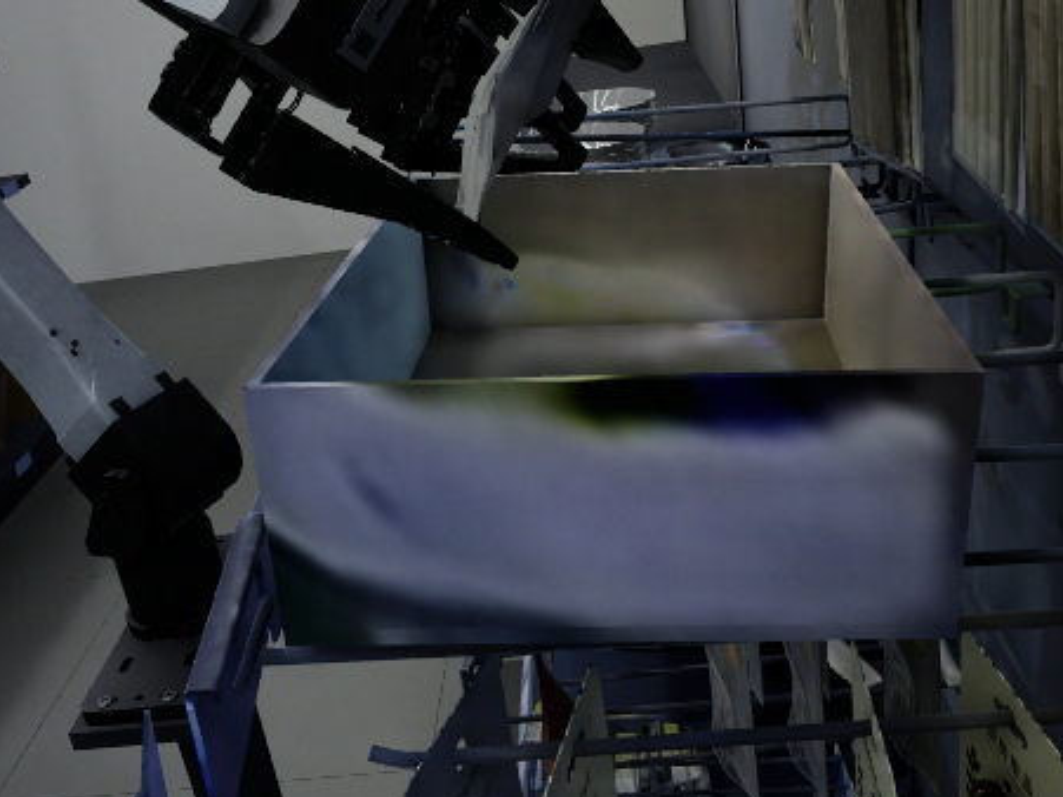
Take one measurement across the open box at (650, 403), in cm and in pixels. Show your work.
True size ≈ 16.9 cm
Edges: (245, 408), (982, 400)
Size in the image = √((982 - 245)² + (408 - 400)²) = 737 px
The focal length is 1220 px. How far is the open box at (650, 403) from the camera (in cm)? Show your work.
Distance from the camera = focal length · true size / size in the image = 1220 · 16.9 / 737 = 28.0 cm
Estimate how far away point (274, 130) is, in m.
0.293
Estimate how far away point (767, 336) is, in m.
0.485
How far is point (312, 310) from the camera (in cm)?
33.7
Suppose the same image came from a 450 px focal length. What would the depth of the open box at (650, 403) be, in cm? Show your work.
Distance from the camera = focal length · true size / size in the image = 450 · 16.9 / 737 = 10.3 cm
